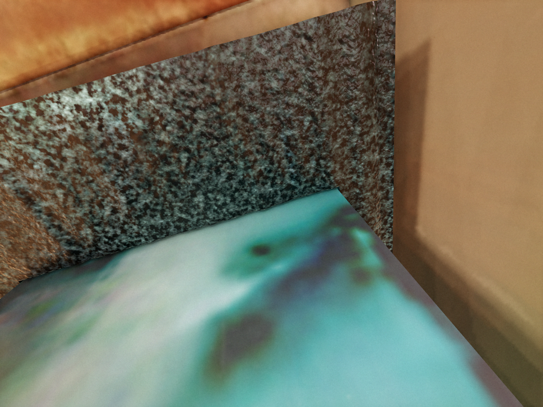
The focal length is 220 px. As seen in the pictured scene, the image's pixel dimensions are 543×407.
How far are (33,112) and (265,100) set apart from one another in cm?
8.1

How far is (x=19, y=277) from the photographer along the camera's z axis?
10.0cm

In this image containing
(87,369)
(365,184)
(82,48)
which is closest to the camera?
(87,369)

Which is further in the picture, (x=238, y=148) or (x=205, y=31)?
(x=205, y=31)

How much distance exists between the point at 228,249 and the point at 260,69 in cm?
6.8

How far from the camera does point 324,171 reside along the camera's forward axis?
9.9 cm

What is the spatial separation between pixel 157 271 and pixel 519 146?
0.12 metres

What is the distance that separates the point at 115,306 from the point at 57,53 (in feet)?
0.50

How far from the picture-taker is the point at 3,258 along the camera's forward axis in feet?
0.31

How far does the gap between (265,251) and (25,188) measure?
0.319 feet

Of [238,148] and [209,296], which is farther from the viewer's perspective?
[238,148]

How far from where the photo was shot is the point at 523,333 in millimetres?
77

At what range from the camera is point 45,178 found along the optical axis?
0.08 meters

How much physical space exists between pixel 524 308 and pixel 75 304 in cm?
15.8

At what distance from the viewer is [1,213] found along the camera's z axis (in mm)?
87

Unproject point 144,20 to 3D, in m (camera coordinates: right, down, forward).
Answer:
(-0.072, -0.104, 0.123)

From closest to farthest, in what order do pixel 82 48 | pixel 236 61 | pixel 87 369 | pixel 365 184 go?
pixel 87 369 < pixel 236 61 < pixel 365 184 < pixel 82 48

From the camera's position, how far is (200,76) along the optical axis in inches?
3.01

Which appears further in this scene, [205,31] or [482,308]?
[205,31]

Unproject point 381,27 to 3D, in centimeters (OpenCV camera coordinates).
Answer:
(4.0, -6.4, 7.9)

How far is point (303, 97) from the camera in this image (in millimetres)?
84

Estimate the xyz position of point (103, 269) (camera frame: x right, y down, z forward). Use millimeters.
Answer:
(-73, 28, 93)

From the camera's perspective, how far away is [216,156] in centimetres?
8.9
